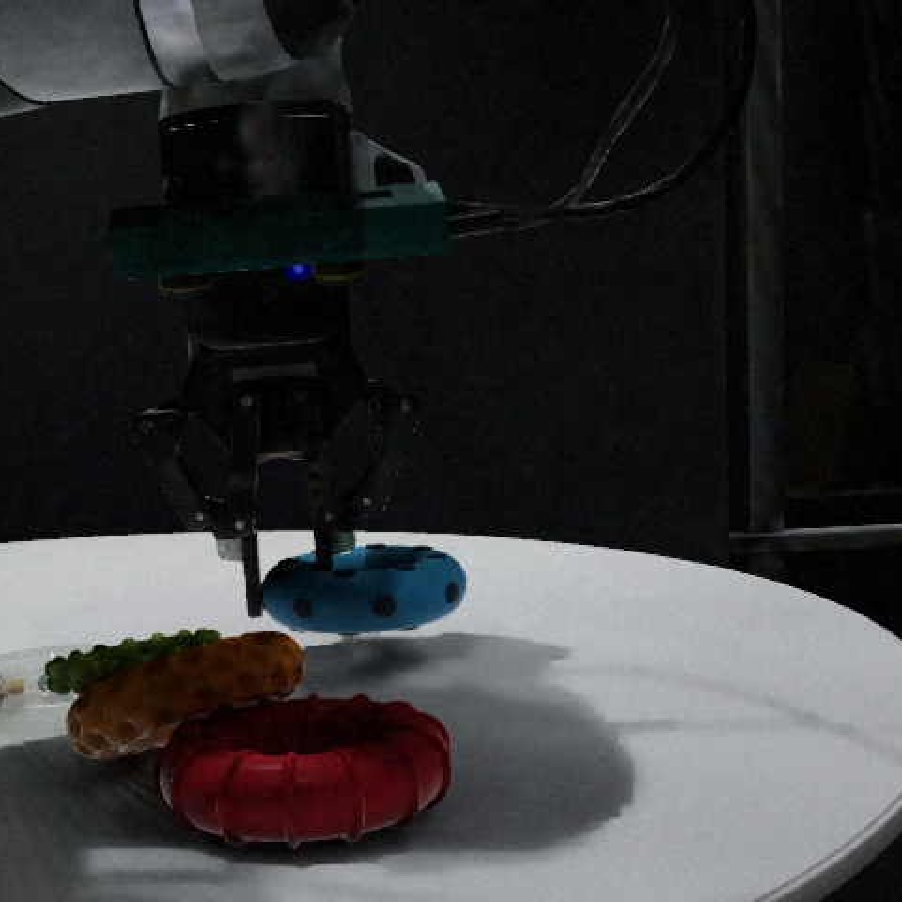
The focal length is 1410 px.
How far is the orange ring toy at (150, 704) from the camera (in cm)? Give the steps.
True span ≈ 8.6 cm
Edge pixels: (68, 736), (301, 648)
Apparent span = sqrt((301 - 68)^2 + (736 - 648)^2) = 249 px
Distance from the camera = focal length * true span / apparent span = 1410 * 8.6 / 249 = 48.7 cm
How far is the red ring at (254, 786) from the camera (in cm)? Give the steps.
True span ≈ 9.4 cm
Edge pixels: (154, 782), (450, 758)
Apparent span = sqrt((450 - 154)^2 + (782 - 758)^2) = 297 px
Distance from the camera = focal length * true span / apparent span = 1410 * 9.4 / 297 = 44.6 cm
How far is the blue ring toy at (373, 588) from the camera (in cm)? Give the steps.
True span ≈ 9.5 cm
Edge pixels: (259, 601), (465, 579)
Apparent span = sqrt((465 - 259)^2 + (601 - 579)^2) = 207 px
Distance from the camera = focal length * true span / apparent span = 1410 * 9.5 / 207 = 64.7 cm
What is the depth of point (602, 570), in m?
0.863
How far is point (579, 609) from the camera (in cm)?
74.7
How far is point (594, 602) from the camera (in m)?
0.765
